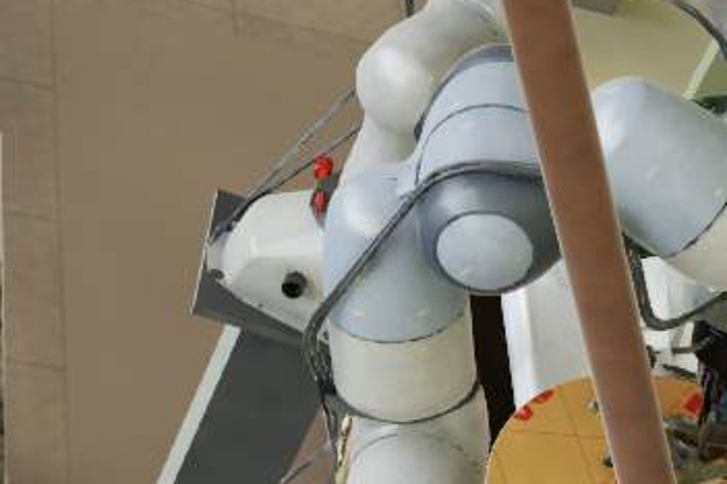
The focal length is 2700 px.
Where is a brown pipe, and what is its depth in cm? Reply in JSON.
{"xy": [537, 29], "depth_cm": 150.4}
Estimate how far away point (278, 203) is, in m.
2.782
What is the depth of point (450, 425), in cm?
215.4
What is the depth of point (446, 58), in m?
2.553
